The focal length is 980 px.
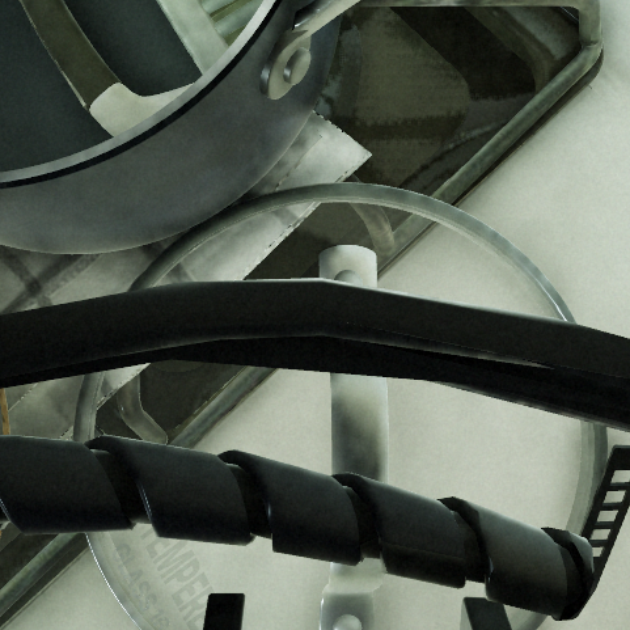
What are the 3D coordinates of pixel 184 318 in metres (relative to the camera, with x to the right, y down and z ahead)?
(-0.010, 0.000, 0.074)

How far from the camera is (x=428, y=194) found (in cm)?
35.8

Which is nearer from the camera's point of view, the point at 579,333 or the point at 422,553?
the point at 579,333

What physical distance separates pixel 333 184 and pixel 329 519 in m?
0.187

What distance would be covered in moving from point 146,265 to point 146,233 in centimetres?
2.4

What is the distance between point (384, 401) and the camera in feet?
0.859

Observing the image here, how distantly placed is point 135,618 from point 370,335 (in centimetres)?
24.1

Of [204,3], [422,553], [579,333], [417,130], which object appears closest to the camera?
[579,333]

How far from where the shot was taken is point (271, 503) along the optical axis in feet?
0.387

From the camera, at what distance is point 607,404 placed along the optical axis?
3.63 inches

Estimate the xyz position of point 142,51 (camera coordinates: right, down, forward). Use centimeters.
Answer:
(-5.6, -8.5, 31.9)

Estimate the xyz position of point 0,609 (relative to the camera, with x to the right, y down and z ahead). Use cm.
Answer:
(-10.5, 9.8, 32.5)

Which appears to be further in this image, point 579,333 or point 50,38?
point 50,38

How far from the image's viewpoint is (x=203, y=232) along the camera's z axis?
29.3 centimetres

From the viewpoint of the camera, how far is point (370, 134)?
37.5cm

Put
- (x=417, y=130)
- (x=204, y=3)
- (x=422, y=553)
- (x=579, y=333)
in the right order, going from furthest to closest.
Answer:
(x=417, y=130), (x=204, y=3), (x=422, y=553), (x=579, y=333)

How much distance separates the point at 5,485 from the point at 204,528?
0.024m

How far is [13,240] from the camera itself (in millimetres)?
279

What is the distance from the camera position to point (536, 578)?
12.9 cm

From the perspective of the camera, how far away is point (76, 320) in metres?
0.072

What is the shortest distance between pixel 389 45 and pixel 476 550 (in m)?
0.287

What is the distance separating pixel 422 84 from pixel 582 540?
10.64 inches
